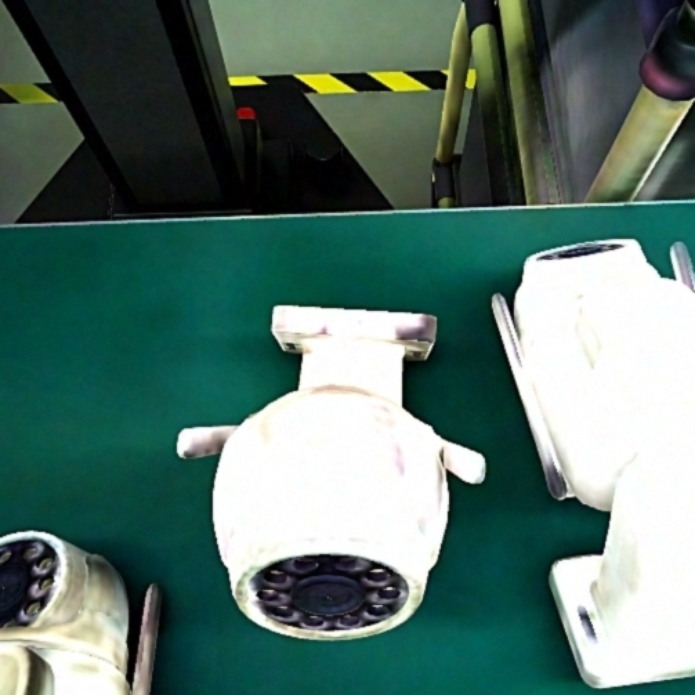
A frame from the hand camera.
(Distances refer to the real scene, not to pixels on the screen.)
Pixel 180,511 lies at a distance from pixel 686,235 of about 34.8 cm.
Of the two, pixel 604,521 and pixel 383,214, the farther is pixel 383,214.
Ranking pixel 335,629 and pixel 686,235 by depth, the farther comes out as pixel 686,235.
